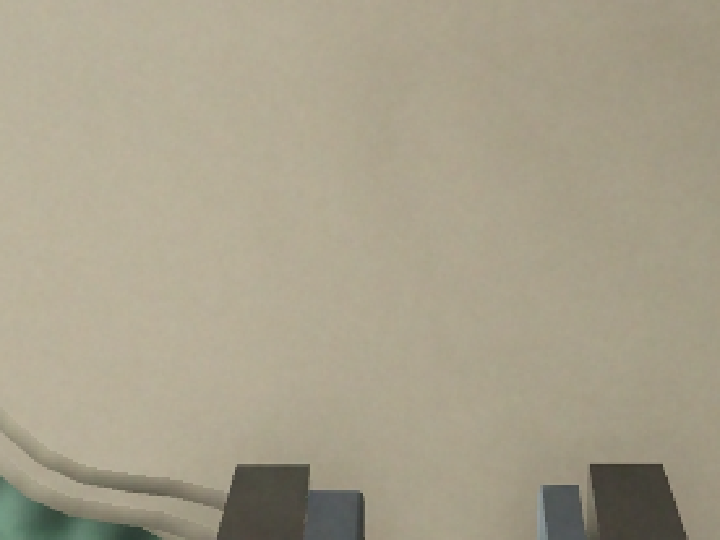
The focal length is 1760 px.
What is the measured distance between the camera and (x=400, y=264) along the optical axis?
13.7 cm

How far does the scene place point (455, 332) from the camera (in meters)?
0.137

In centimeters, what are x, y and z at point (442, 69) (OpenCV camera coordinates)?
(0.6, -1.6, 13.9)

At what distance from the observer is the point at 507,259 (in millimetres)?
137

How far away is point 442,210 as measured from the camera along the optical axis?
13.8cm

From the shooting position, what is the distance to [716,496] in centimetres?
13.6

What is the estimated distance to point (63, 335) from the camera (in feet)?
0.445

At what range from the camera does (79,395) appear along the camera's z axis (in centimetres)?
13.5

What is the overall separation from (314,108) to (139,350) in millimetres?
23

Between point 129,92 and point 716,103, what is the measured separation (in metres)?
0.046

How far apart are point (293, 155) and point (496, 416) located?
0.084ft

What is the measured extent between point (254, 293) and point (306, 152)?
0.038 feet

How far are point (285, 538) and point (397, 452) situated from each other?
0.148ft

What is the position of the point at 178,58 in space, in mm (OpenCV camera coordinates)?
(-14, -16, 138)

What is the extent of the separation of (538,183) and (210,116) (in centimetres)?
2.6

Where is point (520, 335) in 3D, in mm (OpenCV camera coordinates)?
(13, 5, 137)

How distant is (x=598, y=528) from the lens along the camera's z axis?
0.092m

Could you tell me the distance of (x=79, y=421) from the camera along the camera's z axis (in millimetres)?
135
